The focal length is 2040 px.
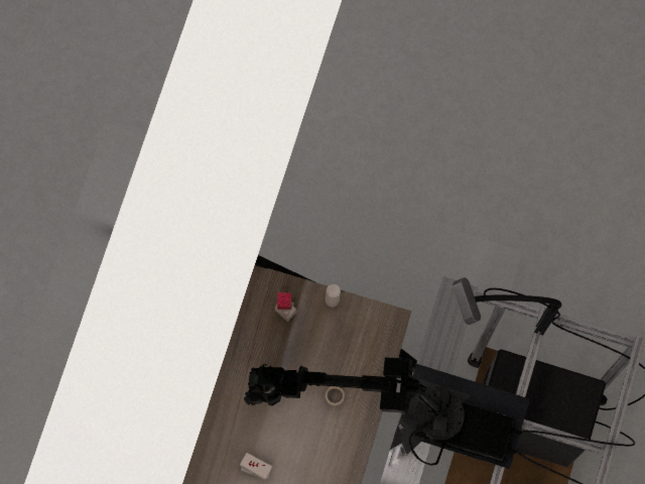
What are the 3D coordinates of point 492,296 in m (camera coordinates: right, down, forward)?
(0.333, 0.108, 4.000)

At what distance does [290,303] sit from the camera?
13.844 feet

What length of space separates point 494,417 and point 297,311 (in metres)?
0.472

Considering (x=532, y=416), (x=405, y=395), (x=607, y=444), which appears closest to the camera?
(x=405, y=395)

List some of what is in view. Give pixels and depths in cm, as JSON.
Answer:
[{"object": "wooden cuboid", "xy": [252, 463], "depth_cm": 418.1}]

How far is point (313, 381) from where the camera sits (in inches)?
155.77

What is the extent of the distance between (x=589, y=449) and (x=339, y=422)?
52.8 centimetres

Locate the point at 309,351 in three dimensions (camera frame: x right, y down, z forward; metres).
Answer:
(-0.026, 0.230, 4.288)

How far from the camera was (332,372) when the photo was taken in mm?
4278

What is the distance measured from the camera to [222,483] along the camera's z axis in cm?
421.6

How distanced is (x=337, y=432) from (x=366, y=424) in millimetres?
63

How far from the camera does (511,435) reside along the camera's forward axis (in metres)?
4.252

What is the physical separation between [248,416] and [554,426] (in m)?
0.718

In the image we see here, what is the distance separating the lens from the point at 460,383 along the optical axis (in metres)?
4.277

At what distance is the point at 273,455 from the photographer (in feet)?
13.886

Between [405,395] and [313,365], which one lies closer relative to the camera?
[405,395]

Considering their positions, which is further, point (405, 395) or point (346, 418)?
point (346, 418)

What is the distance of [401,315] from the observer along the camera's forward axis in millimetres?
4311
